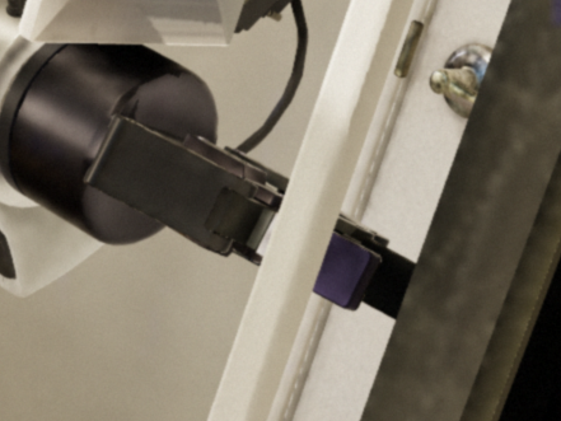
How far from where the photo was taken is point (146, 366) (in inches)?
89.83

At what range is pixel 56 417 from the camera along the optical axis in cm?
235.7

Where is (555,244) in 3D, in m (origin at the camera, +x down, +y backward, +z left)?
(0.011, -0.740, -0.085)

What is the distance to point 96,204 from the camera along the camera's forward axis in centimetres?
90.2

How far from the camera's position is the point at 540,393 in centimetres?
72.5

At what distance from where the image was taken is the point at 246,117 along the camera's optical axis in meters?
2.194

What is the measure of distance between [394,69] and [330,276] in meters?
1.257

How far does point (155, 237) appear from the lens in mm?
2267

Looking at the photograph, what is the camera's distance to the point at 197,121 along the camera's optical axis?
0.926 meters

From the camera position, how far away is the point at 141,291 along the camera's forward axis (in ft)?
7.484

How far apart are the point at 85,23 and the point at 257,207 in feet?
0.821

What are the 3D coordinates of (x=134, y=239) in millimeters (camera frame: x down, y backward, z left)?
(11, -928, 57)

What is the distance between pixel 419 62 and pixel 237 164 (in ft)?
4.039

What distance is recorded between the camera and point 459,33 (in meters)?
2.056

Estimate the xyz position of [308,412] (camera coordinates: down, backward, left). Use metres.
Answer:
(0.185, -2.174, -0.026)

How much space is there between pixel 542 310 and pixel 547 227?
0.027 metres

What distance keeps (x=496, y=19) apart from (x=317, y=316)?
1.054ft
